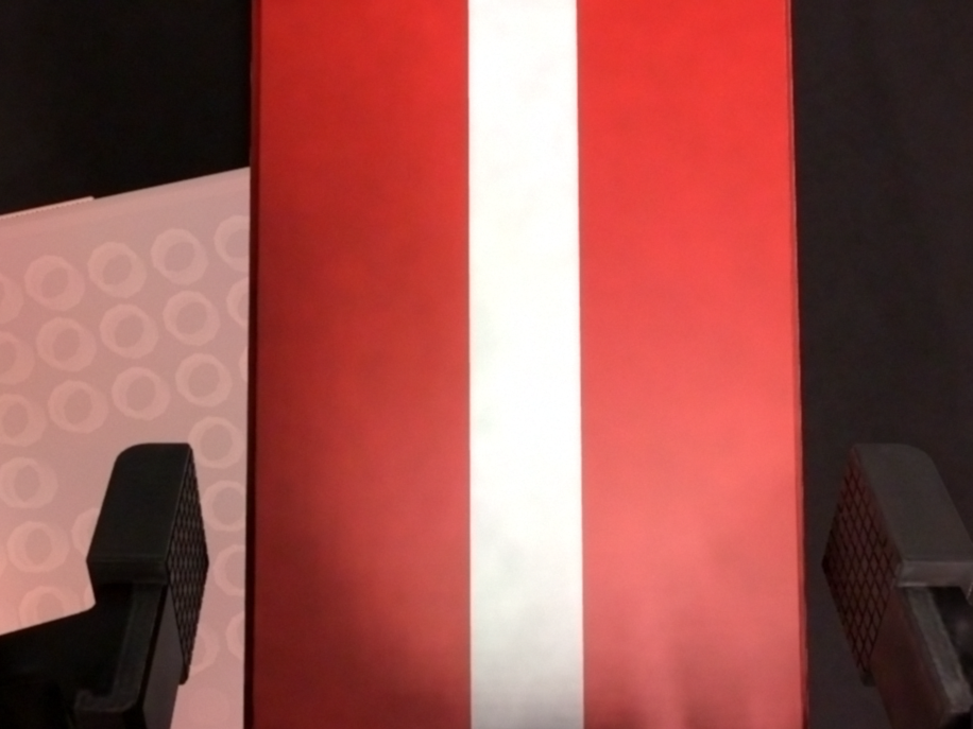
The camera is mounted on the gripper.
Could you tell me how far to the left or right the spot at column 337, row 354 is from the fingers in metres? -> left: 0.020
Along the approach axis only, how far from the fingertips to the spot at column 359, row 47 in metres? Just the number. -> 0.034
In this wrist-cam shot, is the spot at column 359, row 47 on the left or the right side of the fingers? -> left
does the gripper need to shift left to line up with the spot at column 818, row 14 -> No.
